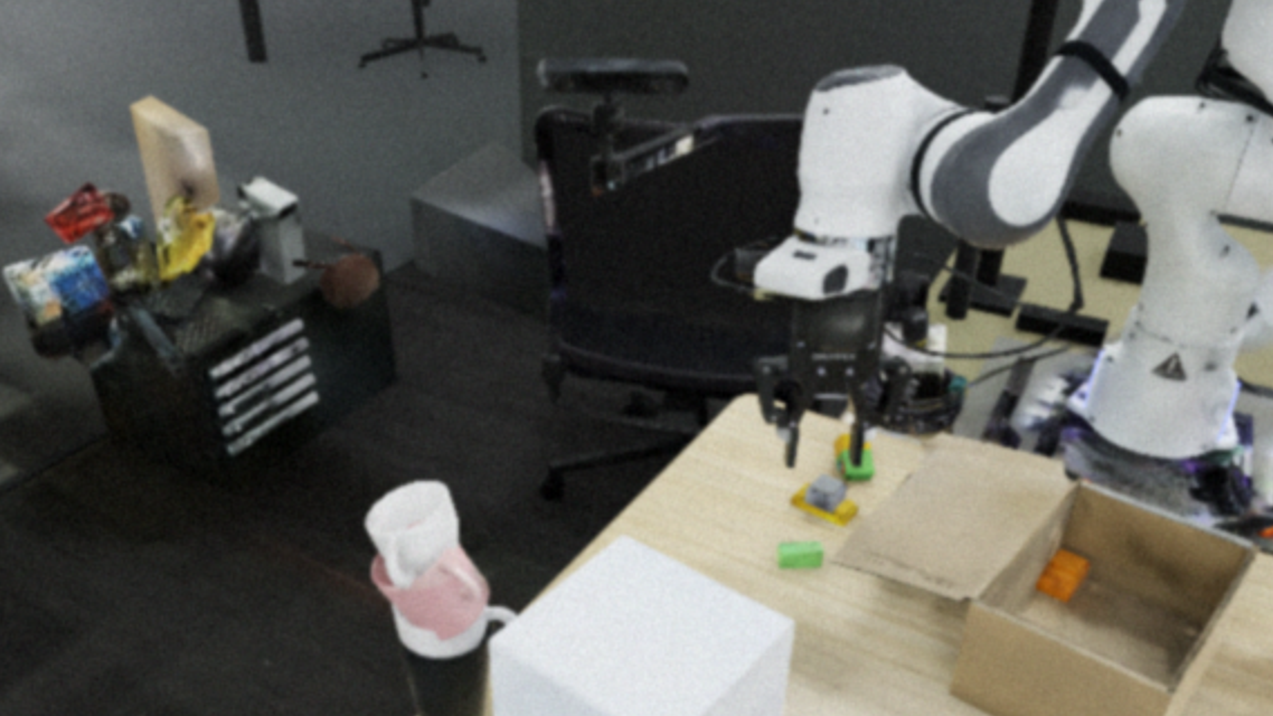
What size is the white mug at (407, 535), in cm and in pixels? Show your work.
Real size: about 6.2 cm
Edge pixels: (378, 550), (455, 513)
Size in the image = sqrt((455 - 378)^2 + (550 - 513)^2) = 85 px
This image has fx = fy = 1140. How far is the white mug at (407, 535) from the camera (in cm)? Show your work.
Distance from the camera = focal length * real size / size in the image = 1140 * 6.2 / 85 = 83.2 cm
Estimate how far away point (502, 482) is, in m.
2.730
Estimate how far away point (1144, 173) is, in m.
1.209
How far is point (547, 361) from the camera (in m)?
2.267
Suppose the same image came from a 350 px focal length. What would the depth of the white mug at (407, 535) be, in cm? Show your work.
Distance from the camera = focal length * real size / size in the image = 350 * 6.2 / 85 = 25.5 cm
